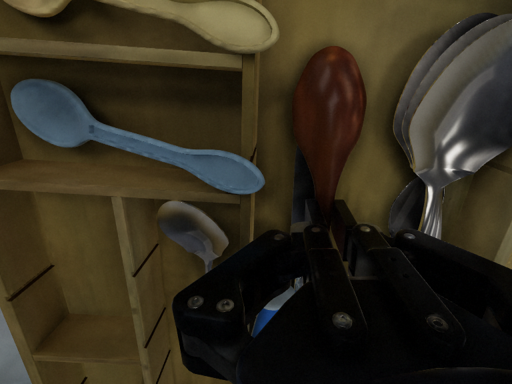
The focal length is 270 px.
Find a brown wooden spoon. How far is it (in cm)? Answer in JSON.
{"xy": [328, 123], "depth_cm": 14.4}
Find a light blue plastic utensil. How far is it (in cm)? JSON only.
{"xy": [65, 113], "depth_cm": 14.8}
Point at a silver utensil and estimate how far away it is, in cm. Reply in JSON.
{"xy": [201, 229], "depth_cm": 16.2}
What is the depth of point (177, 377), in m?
0.241
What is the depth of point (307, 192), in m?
0.168
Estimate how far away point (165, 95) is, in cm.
15.1
